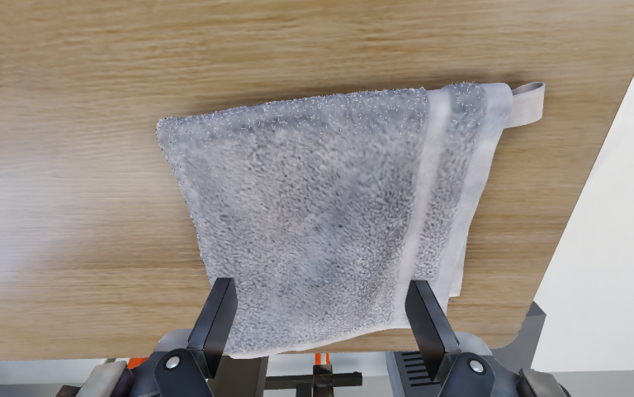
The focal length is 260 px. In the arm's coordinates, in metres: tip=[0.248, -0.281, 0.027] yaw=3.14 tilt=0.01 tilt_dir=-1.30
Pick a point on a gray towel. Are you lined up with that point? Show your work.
Gray towel: at (292, 202)
Going straight down, the gripper lands at: (321, 253)
Gap right in the image ≈ -0.017 m
Gap up in the image ≈ 0.033 m
Image right, in the arm's axes = (cos(yaw), sin(yaw)) = (cos(3.14), sin(3.14)) = (-1.000, 0.002)
Image up, in the arm's axes = (-sin(yaw), cos(yaw)) = (-0.002, -1.000)
Move = gap right × image right + gap up × image up = -0.017 × (-1.000, 0.002) + 0.033 × (-0.002, -1.000) = (0.017, -0.033) m
Goal = tip + move = (0.248, -0.281) + (0.017, -0.033) = (0.265, -0.314) m
Distance to move = √(0.017² + (-0.033)²) = 0.037 m
Lined up (within 0.02 m)? 0.037 ≥ 0.02, so no
